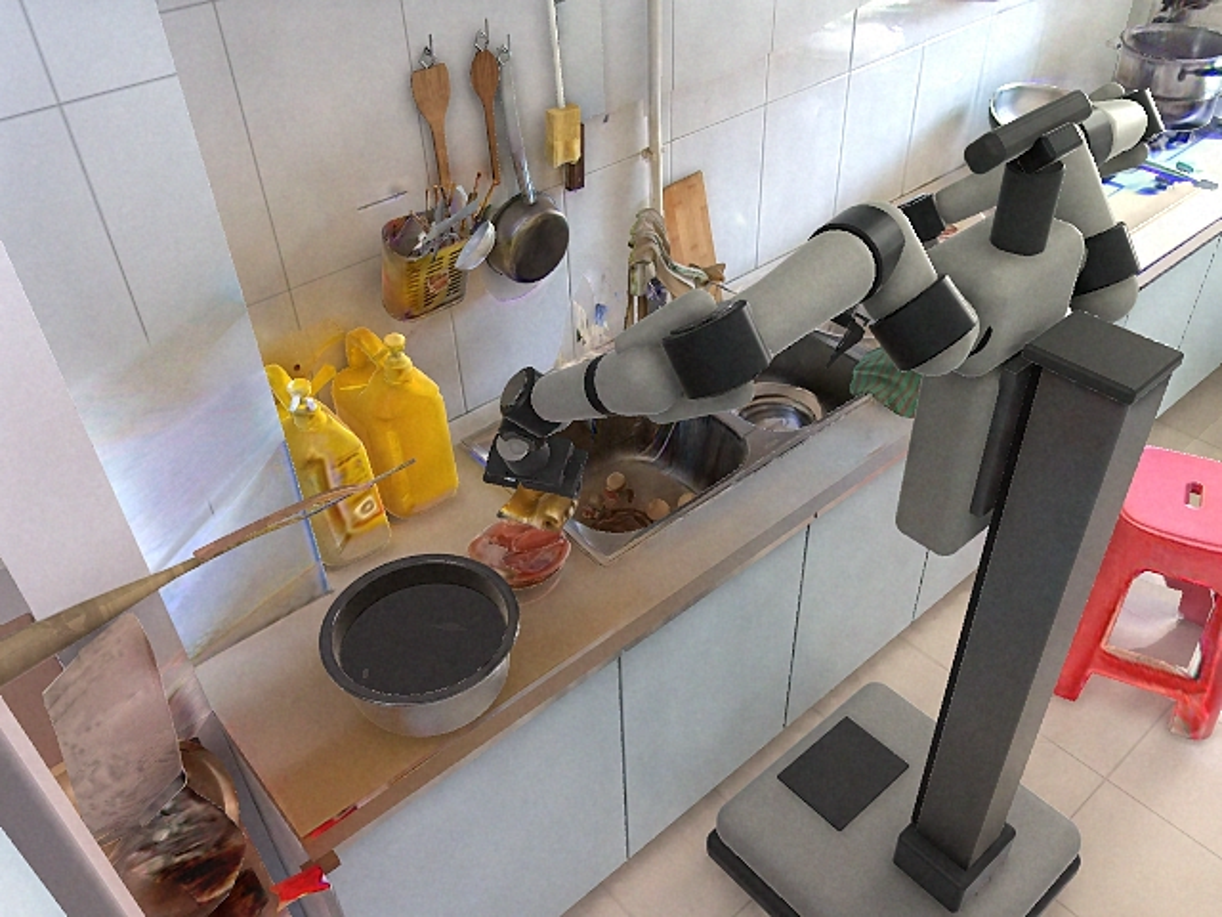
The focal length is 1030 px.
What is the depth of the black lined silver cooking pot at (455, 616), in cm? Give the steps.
Physical span ≈ 24.4 cm
Edges: (355, 704), (497, 573)
Span in the image = sqrt((497 - 355)^2 + (704 - 573)^2) = 193 px
Distance from the camera = focal length * physical span / span in the image = 1030 * 24.4 / 193 = 130.2 cm
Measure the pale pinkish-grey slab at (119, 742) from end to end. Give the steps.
Physical span ≈ 22.5 cm
Edges: (88, 643), (146, 824)
Span in the image = sqrt((146 - 88)^2 + (824 - 643)^2) = 190 px
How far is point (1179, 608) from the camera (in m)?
2.38
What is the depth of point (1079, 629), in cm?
214.4
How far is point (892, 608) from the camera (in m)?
2.19
